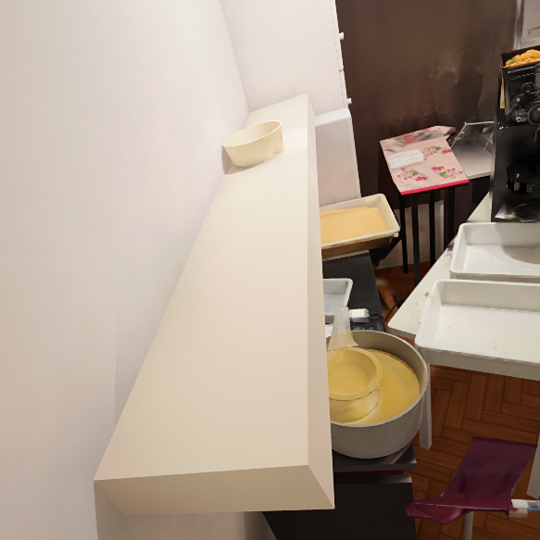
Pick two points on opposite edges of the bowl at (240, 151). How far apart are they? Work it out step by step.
Actual size ≈ 17.2 cm
Edge pixels: (228, 154), (282, 133)
Size in pixels = sqrt((282 - 228)^2 + (154 - 133)^2) = 58 px
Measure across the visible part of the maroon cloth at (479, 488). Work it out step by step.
Actual size ≈ 15.0 cm
Edge pixels: (458, 466), (502, 512)
Size in pixels = sqrt((502 - 458)^2 + (512 - 466)^2) = 64 px
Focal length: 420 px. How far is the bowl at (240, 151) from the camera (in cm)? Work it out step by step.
Distance from the camera = focal length * actual size / size in pixels = 420 * 17.2 / 58 = 124.6 cm
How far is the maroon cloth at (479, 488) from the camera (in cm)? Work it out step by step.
Distance from the camera = focal length * actual size / size in pixels = 420 * 15.0 / 64 = 98.4 cm
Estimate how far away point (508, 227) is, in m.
1.431
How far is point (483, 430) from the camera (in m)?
1.722
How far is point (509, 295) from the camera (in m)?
1.210
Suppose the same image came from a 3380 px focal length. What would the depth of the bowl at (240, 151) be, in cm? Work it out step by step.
Distance from the camera = focal length * actual size / size in pixels = 3380 * 17.2 / 58 = 1002.3 cm
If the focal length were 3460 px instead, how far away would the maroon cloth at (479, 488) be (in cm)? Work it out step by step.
Distance from the camera = focal length * actual size / size in pixels = 3460 * 15.0 / 64 = 810.9 cm
